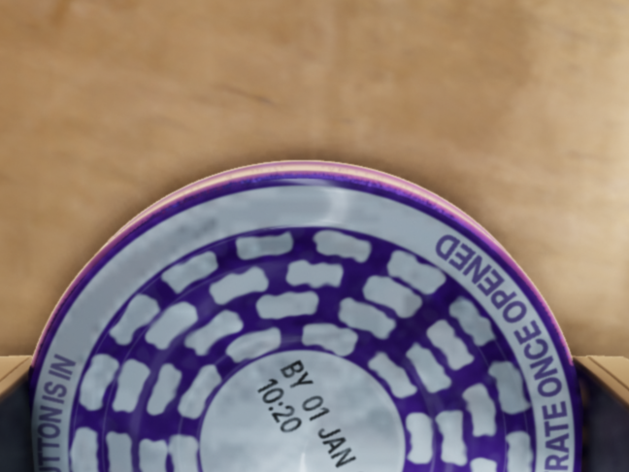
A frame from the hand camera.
Camera distance of point <584, 191>?
A. 9.7 centimeters
B. 4.7 centimeters
-> A. 9.7 centimeters
Does point <349, 166> fall at a range of less than 6 centimeters from the camera?
A. No
B. Yes
-> A. No
whether point <36, 319> is farther from the viewer than point <559, 362>
A. Yes
B. No
-> A. Yes
how far apart point <349, 166> and point <331, 35>
A. 0.5 centimeters
B. 2.2 centimeters
C. 4.6 centimeters
D. 1.1 centimeters
-> B. 2.2 centimeters
What depth does the camera see point <163, 84> at?
A. 15.7 centimeters
B. 9.4 centimeters
-> B. 9.4 centimeters
